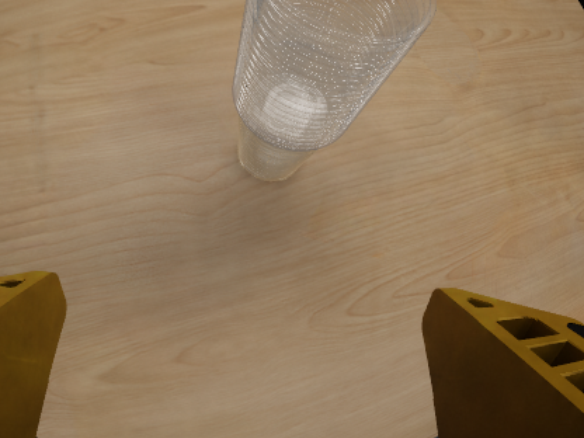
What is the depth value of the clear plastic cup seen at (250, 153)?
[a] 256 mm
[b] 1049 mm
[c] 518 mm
[a]
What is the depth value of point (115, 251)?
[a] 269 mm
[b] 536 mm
[a]
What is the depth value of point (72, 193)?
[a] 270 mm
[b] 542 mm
[a]
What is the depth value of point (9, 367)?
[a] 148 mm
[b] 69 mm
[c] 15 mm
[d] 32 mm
[b]
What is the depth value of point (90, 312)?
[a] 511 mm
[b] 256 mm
[b]
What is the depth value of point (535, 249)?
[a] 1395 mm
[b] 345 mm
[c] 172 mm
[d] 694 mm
[b]
